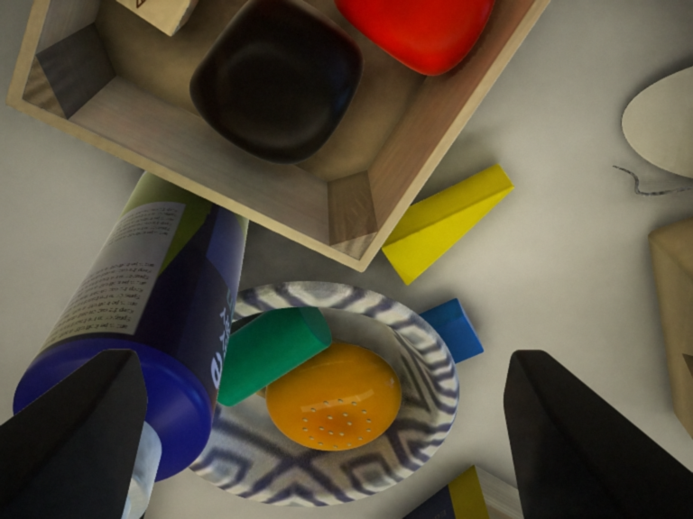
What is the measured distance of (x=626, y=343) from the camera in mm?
329

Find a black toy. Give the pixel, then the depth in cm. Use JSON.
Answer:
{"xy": [274, 101], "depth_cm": 19.5}

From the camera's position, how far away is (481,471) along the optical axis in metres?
0.375

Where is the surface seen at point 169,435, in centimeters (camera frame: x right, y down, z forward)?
(-4.6, 4.5, 15.2)

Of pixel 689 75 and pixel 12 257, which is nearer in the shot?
pixel 689 75

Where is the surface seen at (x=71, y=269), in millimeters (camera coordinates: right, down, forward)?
(-133, 5, 287)

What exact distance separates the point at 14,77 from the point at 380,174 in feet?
0.433

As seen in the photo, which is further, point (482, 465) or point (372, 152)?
point (482, 465)

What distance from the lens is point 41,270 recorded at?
286 millimetres

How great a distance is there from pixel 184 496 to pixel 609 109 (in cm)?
33.1

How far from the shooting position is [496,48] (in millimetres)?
187

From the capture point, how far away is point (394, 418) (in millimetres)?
320

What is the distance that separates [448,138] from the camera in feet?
0.645

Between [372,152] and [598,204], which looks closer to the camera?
[372,152]

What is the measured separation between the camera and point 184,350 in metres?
0.157

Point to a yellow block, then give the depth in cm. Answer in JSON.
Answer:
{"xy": [443, 222], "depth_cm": 25.0}

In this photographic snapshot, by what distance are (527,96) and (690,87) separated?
0.224 ft

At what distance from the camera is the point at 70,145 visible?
254mm

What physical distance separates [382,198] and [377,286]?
8.3cm
